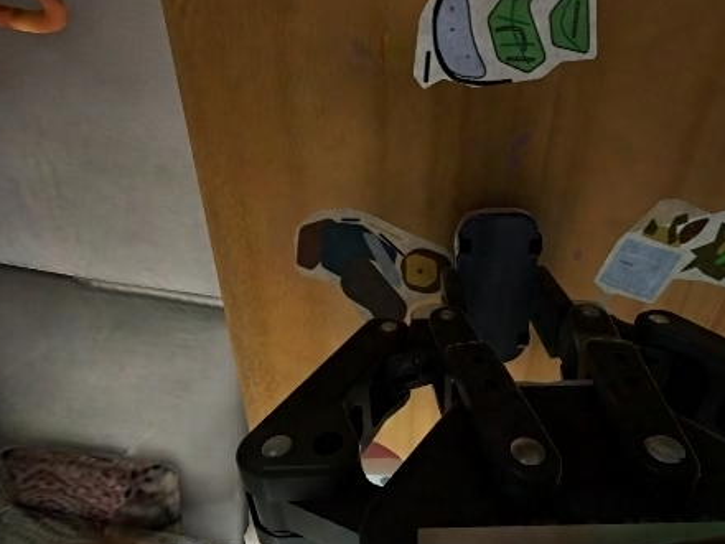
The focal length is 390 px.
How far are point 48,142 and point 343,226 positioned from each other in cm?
75.7

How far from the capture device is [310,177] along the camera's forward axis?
16.2 cm

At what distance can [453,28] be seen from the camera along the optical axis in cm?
13.4

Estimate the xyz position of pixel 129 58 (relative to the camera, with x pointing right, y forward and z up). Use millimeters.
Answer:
(-334, 647, 313)

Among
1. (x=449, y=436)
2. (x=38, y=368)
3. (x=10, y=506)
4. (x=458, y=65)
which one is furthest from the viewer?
(x=10, y=506)

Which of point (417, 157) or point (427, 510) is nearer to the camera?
point (427, 510)

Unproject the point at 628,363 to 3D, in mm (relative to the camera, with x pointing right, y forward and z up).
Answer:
(62, 82, -21)

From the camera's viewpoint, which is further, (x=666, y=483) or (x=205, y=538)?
(x=205, y=538)

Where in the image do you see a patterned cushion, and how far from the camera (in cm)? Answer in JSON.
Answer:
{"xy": [142, 493], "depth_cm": 98.7}

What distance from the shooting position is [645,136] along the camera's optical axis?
138 millimetres

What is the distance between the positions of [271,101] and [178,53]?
0.03 m

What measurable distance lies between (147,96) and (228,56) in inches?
24.38

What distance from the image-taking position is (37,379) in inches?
37.52

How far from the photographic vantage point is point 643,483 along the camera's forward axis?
6.0 cm

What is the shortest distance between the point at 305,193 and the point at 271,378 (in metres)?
0.10

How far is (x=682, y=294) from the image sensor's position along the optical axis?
0.16 meters

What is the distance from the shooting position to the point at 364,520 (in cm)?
6.8

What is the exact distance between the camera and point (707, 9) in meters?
0.12
